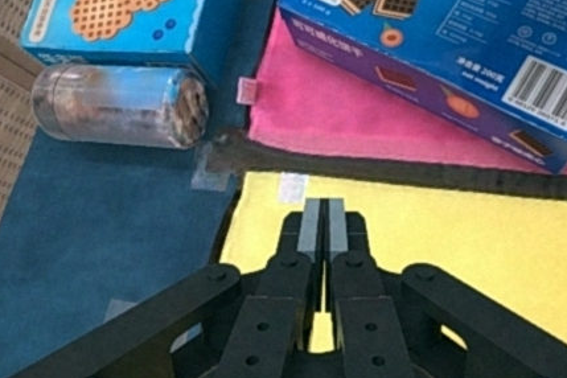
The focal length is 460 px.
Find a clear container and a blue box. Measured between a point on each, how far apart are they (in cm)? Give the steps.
Clear container: at (97, 106), depth ≈ 31.6 cm
Blue box: at (448, 35), depth ≈ 28.5 cm
Offset across the image ≈ 23.6 cm
Depth offset = 31.6 - 28.5 = 3.1 cm
Distance = √(offset across the image² + depth offset²) = √(23.6² + 3.1²) = 23.8 cm
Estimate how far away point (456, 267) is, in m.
0.292
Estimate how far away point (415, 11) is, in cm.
29.5
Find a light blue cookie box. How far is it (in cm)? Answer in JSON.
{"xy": [135, 1], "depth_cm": 34.3}
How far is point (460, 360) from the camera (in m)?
0.118
